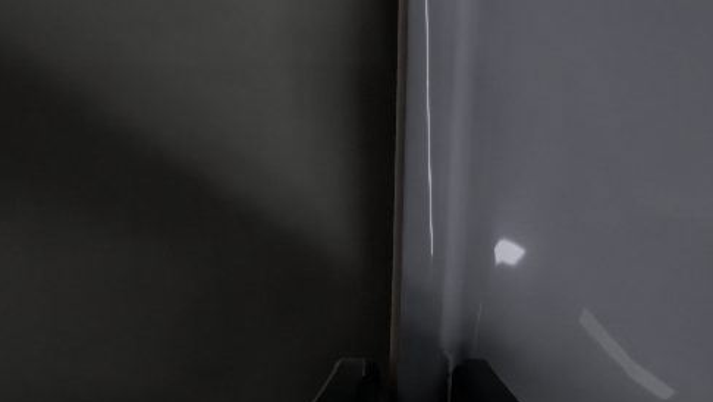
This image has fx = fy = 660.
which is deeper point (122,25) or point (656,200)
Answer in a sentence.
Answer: Of point (122,25) and point (656,200), the more remote from the camera is point (656,200).
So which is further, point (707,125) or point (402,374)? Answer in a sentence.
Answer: Of point (707,125) and point (402,374), the one sitting further away is point (707,125).
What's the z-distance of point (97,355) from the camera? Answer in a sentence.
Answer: From the lens, point (97,355) is about 117 mm away.
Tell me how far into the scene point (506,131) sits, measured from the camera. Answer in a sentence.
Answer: In this image, the depth of point (506,131) is roughly 111 mm.
